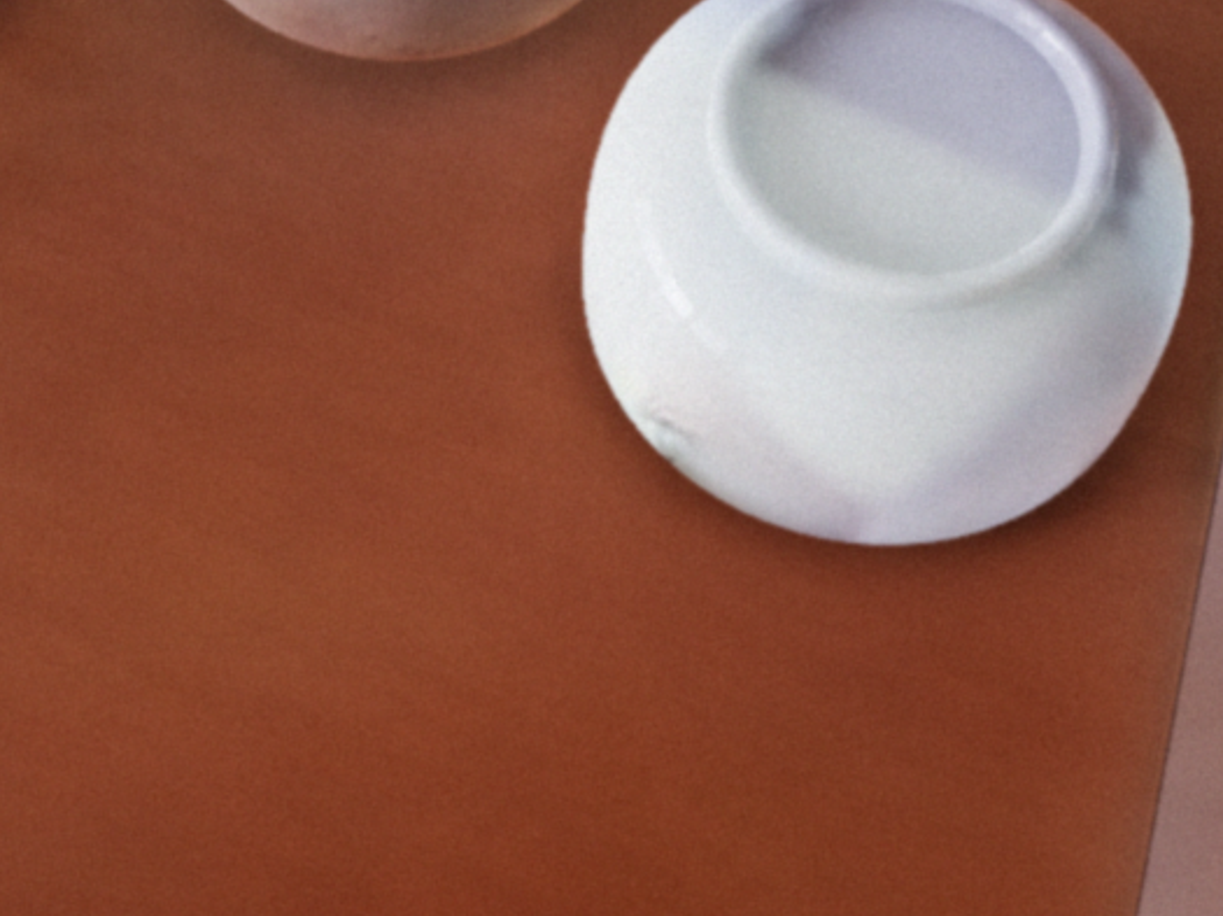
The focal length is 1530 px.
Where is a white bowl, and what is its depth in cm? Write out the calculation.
Position in the image: (846, 304)
Endpoints: (598, 149), (1166, 338)
Size in the image = √((1166 - 598)² + (338 - 149)²) = 599 px
Physical size ≈ 10.4 cm
Distance from the camera = focal length × physical size / size in the image = 1530 × 10.4 / 599 = 26.6 cm
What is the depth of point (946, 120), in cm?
26.3
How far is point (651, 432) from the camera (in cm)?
28.7
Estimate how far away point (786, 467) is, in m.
0.264
